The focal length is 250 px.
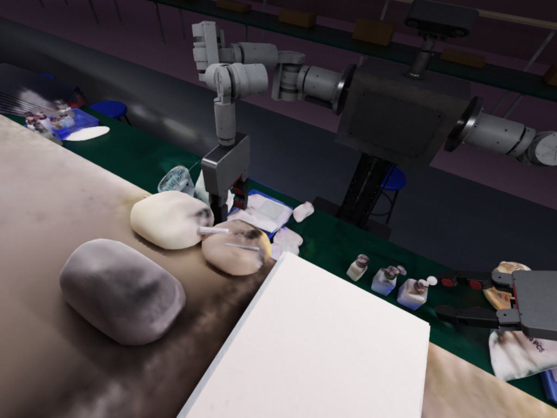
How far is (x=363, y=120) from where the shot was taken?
0.81 metres

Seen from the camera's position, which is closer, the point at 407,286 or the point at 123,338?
the point at 123,338

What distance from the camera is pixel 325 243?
1007 millimetres

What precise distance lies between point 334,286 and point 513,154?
751 millimetres

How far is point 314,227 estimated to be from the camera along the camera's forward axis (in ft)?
3.48

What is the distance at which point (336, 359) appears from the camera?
0.961 feet

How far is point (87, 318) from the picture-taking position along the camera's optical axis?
298 mm

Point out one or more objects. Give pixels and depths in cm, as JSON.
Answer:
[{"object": "fluid dispenser", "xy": [409, 296], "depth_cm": 81.1}, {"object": "blue stool", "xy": [395, 184], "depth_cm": 176.9}]

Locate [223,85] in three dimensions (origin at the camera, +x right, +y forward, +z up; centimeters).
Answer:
(-11.7, 53.0, 26.2)

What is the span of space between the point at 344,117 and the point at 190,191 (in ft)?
2.34

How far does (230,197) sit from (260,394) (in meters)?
0.83

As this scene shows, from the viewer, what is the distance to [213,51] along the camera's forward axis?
704 mm

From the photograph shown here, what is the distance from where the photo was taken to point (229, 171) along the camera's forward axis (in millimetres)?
690

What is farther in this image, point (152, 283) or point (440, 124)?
point (440, 124)

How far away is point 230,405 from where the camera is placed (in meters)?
0.26

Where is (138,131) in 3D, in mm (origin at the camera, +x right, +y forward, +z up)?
(-797, 1425, 443)

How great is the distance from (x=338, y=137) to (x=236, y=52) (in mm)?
431

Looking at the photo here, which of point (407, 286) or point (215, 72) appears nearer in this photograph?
point (215, 72)
